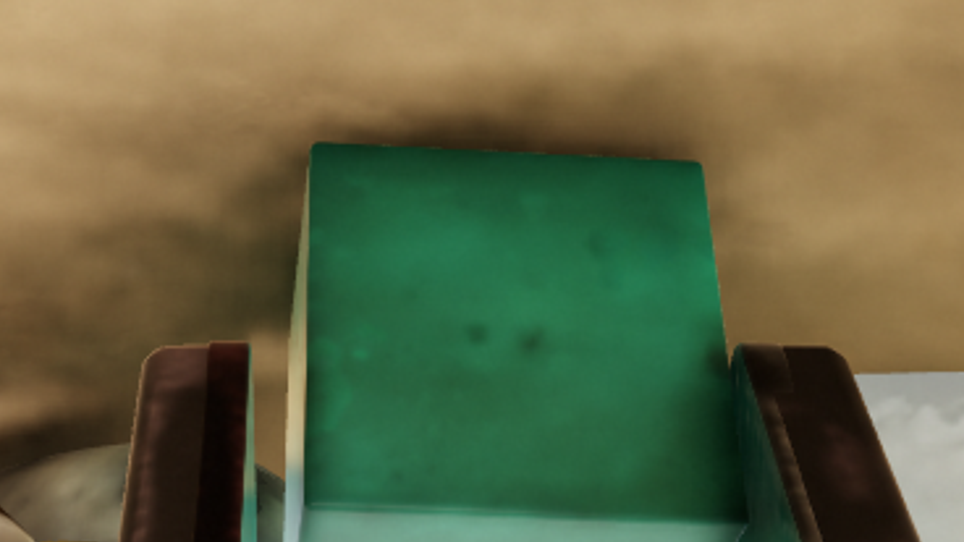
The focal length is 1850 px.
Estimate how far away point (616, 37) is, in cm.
12.6
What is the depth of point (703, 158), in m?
0.138
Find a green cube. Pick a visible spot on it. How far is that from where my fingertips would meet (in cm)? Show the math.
Where the fingertips would meet: pixel (494, 430), depth ~ 12.9 cm
Green cube: pixel (444, 357), depth ~ 12.5 cm
Ahead = object depth - fingertip depth = 12.5 - 12.9 = -0.4 cm
Right of the fingertips ~ -0.4 cm
Down from the fingertips ~ -0.6 cm
Distance = sqrt(ahead**2 + right**2 + down**2) = sqrt((-0.4)**2 + (-0.4)**2 + (-0.6)**2) = 0.8 cm
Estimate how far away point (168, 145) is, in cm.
13.5
